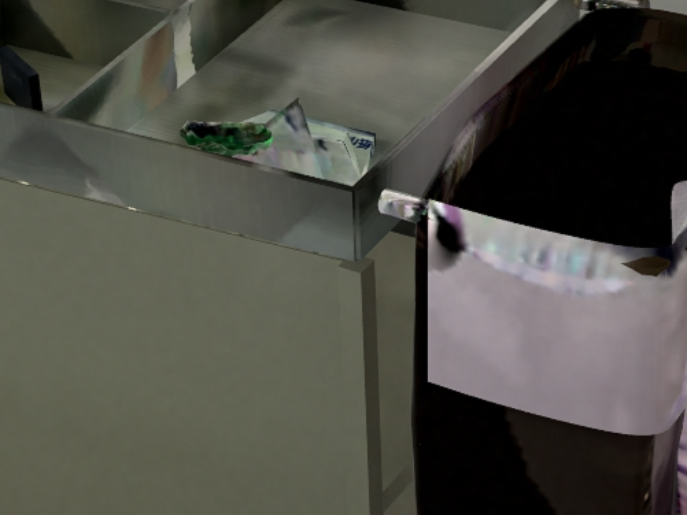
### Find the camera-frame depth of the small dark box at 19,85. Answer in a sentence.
I'd say 3.38 meters.

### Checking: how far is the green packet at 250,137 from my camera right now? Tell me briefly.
3.21 meters from the camera.

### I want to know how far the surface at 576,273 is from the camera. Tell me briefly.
About 3.00 meters.

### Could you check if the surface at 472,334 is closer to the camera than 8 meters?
yep

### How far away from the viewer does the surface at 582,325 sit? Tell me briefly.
Roughly 3.02 meters.

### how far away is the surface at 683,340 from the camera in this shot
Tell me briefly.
Somewhere near 3.04 meters.

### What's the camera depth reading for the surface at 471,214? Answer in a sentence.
The depth is 3.05 meters.

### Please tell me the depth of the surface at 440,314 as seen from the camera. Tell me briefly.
3.10 meters.

